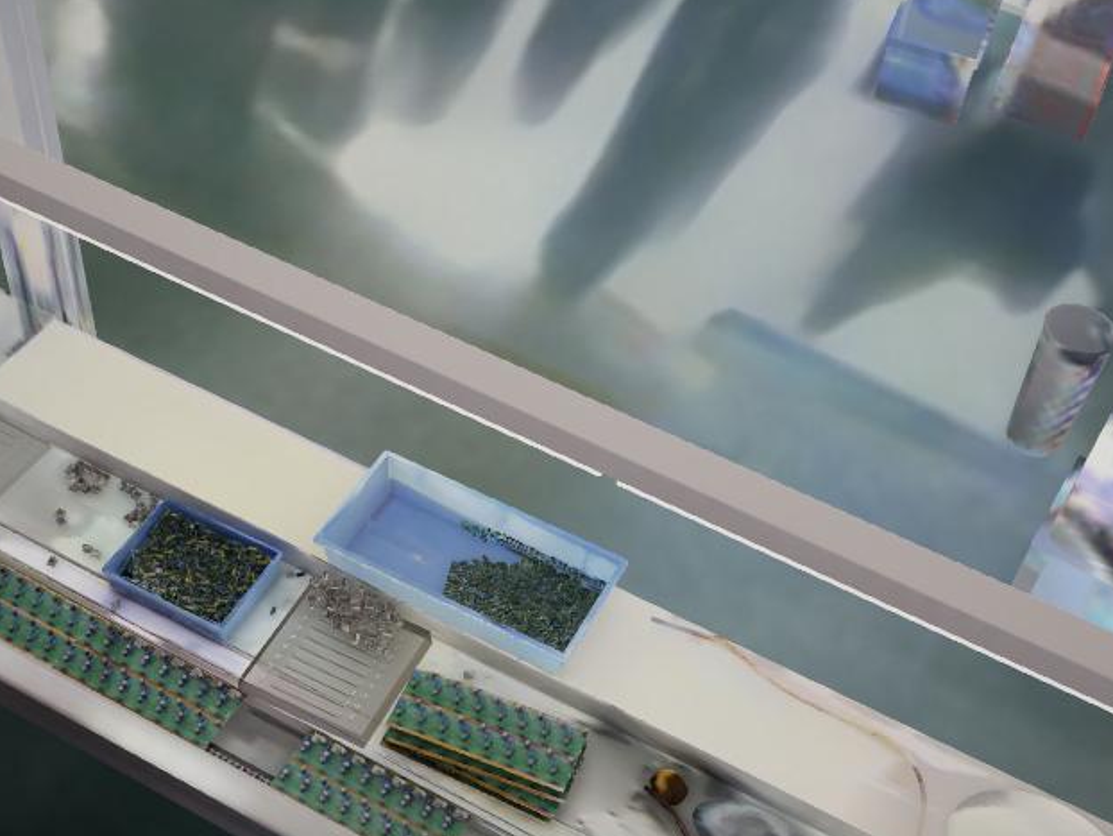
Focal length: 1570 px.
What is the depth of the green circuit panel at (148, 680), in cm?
206.2
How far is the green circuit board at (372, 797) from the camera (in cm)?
196.8
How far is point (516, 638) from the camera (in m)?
2.213
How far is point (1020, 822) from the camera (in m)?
2.133
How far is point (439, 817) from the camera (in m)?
1.994
